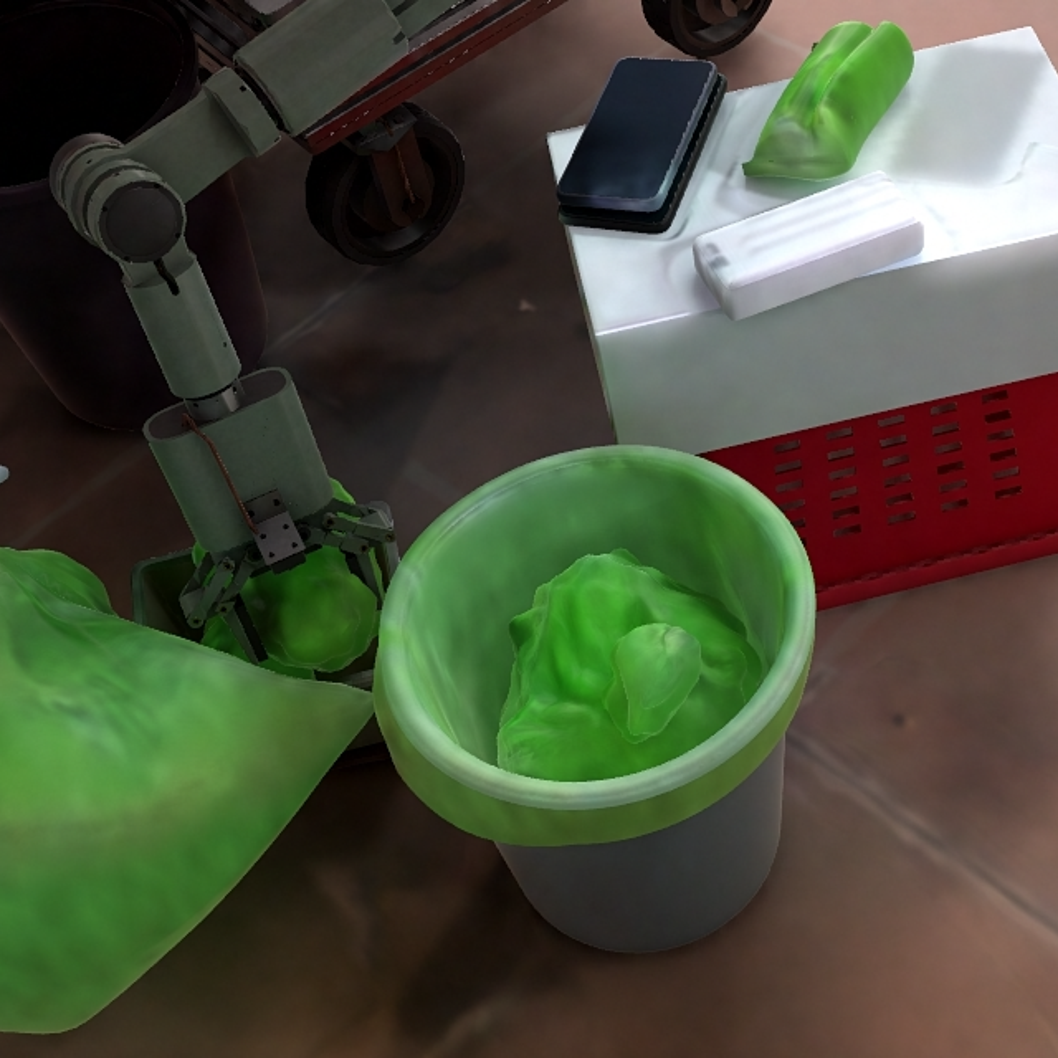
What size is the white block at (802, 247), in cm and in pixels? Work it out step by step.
Physical size ≈ 14.0 cm
Opposite edges: (704, 283), (912, 207)
Apparent size = √((912 − 704)² + (283 − 207)²) = 221 px
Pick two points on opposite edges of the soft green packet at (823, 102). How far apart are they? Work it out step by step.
Physical size ≈ 6.4 cm
Opposite edges: (790, 81), (871, 132)
Apparent size = √((871 − 790)² + (132 − 81)²) = 96 px
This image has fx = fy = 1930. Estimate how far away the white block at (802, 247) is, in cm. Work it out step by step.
Depth = focal length × physical size ÷ apparent size = 1930 × 14.0 ÷ 221 = 122.3 cm
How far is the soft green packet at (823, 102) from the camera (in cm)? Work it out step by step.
Depth = focal length × physical size ÷ apparent size = 1930 × 6.4 ÷ 96 = 128.7 cm
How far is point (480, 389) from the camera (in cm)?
167.5
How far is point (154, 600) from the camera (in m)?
1.449
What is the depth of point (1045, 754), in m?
1.389
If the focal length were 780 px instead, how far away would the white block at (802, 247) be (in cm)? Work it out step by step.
Depth = focal length × physical size ÷ apparent size = 780 × 14.0 ÷ 221 = 49.4 cm
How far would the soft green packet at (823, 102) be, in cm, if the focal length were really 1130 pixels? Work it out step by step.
Depth = focal length × physical size ÷ apparent size = 1130 × 6.4 ÷ 96 = 75.3 cm
